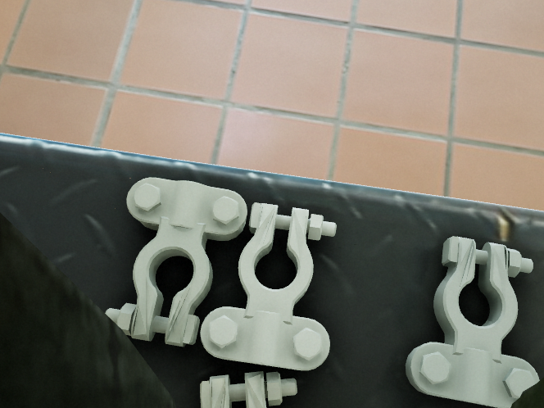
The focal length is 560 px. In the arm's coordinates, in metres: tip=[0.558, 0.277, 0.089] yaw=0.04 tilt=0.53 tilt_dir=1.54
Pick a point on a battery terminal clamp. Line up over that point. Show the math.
Battery terminal clamp: at (173, 216)
Going straight down, the gripper lands at: (293, 376)
Error right in the image ≈ -0.048 m
Error up in the image ≈ 0.058 m
Image right, in the arm's axes = (cos(yaw), sin(yaw)) = (cos(0.04), sin(0.04)) = (0.999, 0.040)
Image up, in the arm's axes = (-sin(yaw), cos(yaw)) = (-0.040, 0.999)
Move = error right · image right + error up · image up = -0.048 · (0.999, 0.040) + 0.058 · (-0.040, 0.999) = (-0.050, 0.056) m
Target = tip + move = (0.558, 0.277) + (-0.050, 0.056) = (0.508, 0.333) m
Length of the move = √((-0.050)² + 0.056²) = 0.075 m
Lined up to begin with (within 0.02 m)? 0.075 ≥ 0.02, so no
